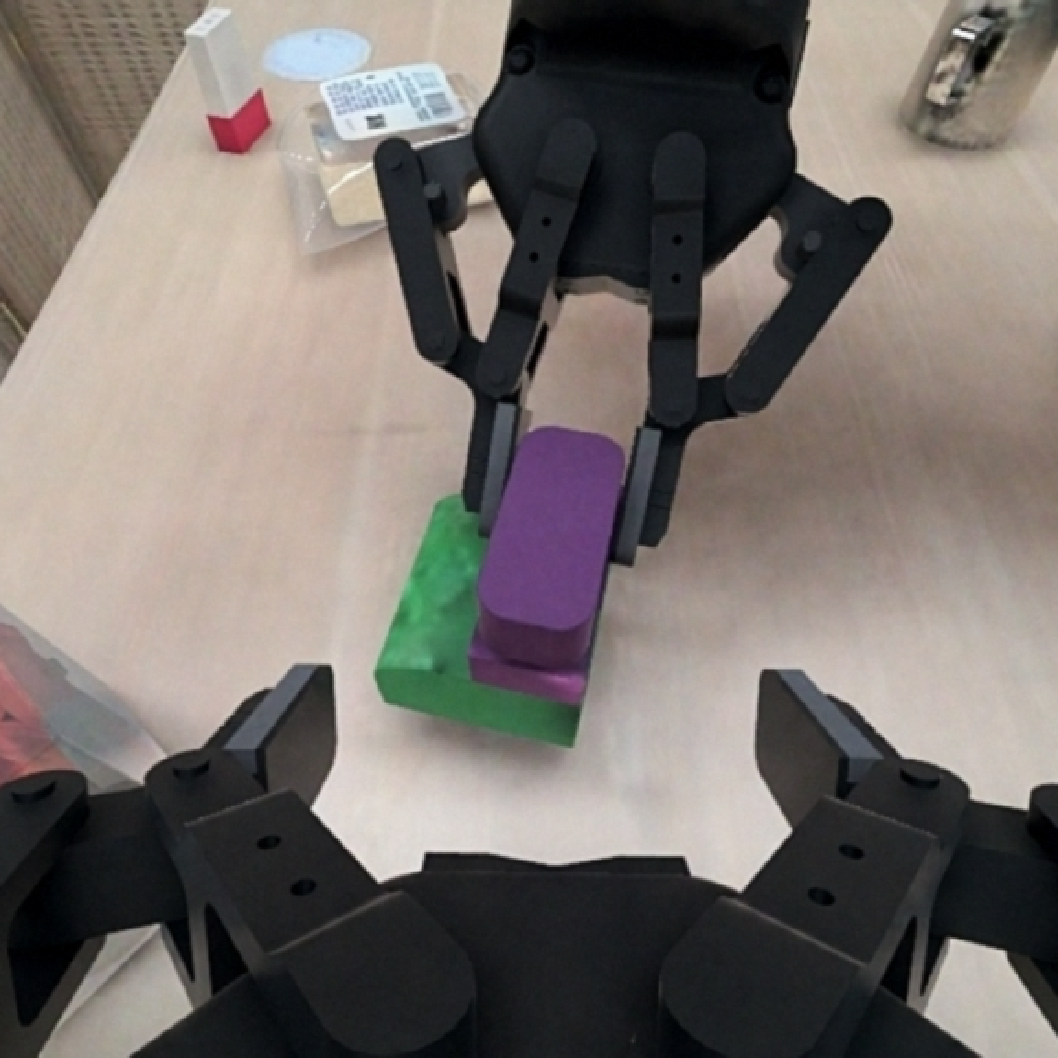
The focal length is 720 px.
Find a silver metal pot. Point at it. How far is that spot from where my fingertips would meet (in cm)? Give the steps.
Where the fingertips would meet: pixel (544, 698), depth ≈ 15.2 cm
Silver metal pot: pixel (989, 52), depth ≈ 40.0 cm
Ahead = object depth - fingertip depth = 40.0 - 15.2 = 24.8 cm
Right of the fingertips ≈ 25.7 cm
Down from the fingertips ≈ -30.0 cm
Straight-line distance = sqrt(ahead^2 + right^2 + down^2) = sqrt(24.8^2 + 25.7^2 + (-30.0)^2) = 46.6 cm
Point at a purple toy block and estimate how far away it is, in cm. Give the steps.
Location: (555, 496)
Edge pixels: (519, 692), (571, 428)
Span in the image = sqrt((571 - 519)^2 + (692 - 428)^2) = 269 px
Actual span ≈ 7.1 cm
Depth = focal length * actual span / span in the image = 720 * 7.1 / 269 = 19.0 cm
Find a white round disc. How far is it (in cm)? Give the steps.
Location: (296, 63)
Edge pixels: (262, 56), (371, 56)
Span in the image = 371 - 262 = 109 px
Actual span ≈ 7.7 cm
Depth = focal length * actual span / span in the image = 720 * 7.7 / 109 = 50.9 cm
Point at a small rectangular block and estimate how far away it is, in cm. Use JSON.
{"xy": [239, 129], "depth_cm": 43.7}
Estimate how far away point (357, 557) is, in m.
0.287
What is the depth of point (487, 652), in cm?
18.1
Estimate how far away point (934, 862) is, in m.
0.080
